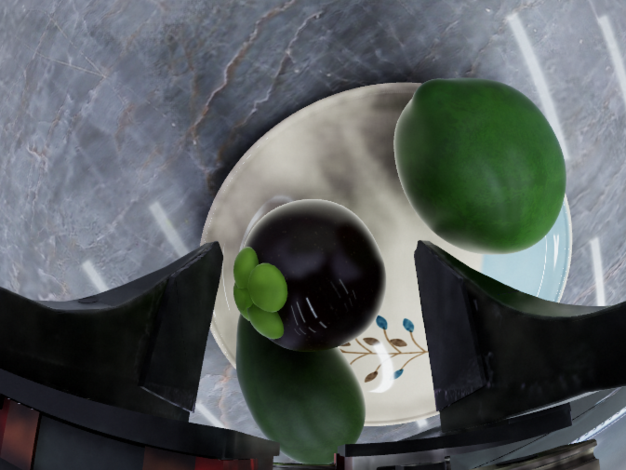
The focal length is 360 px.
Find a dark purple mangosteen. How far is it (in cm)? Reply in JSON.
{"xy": [311, 275], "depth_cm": 11.7}
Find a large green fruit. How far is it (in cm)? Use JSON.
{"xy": [467, 138], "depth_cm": 10.1}
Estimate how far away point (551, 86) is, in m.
0.156
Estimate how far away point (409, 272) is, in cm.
18.0
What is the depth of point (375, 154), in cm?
16.3
